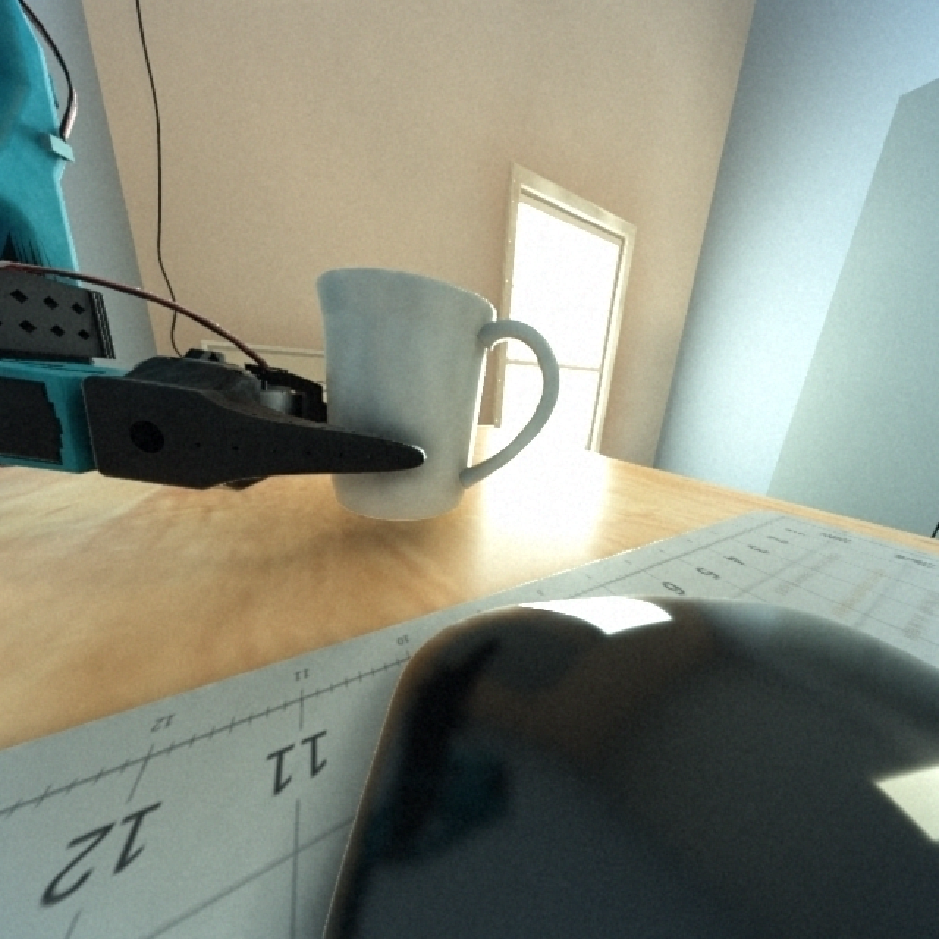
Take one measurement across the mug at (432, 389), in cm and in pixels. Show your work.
Physical size ≈ 9.6 cm
Endpoints: (327, 398), (560, 380)
Apparent size = √((560 − 327)² + (398 − 380)²) = 234 px
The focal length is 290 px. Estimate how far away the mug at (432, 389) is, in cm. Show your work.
Depth = focal length × physical size / apparent size = 290 × 9.6 / 234 = 11.9 cm
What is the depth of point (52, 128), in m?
0.11
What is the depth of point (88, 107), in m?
0.64
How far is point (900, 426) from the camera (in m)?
1.07
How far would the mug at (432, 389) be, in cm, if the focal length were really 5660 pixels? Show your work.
Depth = focal length × physical size / apparent size = 5660 × 9.6 / 234 = 232.2 cm
